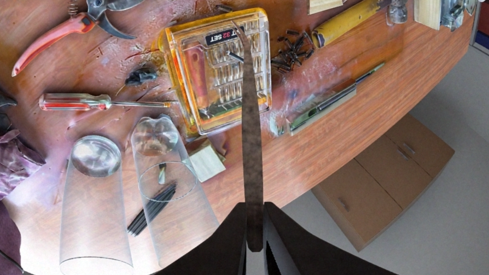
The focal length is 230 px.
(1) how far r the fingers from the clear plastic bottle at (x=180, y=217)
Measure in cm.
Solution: 8.9
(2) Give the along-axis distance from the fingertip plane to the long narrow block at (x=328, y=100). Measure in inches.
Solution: 10.4
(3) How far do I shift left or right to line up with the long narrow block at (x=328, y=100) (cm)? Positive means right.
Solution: +12.5
